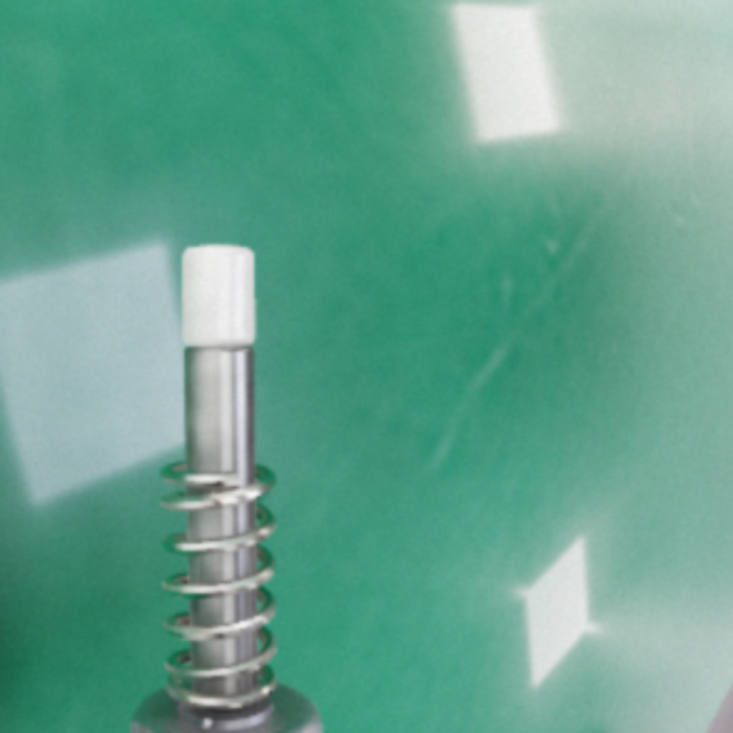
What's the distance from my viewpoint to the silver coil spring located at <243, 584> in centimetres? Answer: 7.9 centimetres
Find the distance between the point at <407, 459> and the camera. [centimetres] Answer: 21.4 centimetres
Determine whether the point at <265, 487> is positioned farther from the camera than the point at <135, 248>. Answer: No
